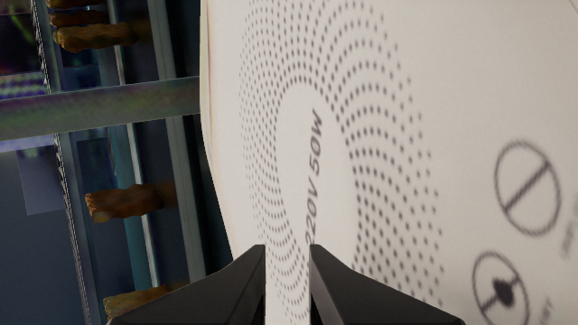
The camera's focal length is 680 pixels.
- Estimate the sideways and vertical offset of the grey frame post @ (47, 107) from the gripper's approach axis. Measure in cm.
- 14.0 cm to the left, then 3.2 cm down
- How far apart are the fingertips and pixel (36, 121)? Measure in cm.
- 26.2 cm
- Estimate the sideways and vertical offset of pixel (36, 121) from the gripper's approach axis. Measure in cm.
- 14.5 cm to the left, then 3.9 cm down
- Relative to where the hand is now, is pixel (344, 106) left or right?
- Right
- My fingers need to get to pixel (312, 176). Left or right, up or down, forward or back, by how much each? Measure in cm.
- 0.8 cm to the right, then 0.8 cm up, then 3.8 cm forward
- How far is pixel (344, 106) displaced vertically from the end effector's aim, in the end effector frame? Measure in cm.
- 3.8 cm up
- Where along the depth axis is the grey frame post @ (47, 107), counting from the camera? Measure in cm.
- 39.3 cm
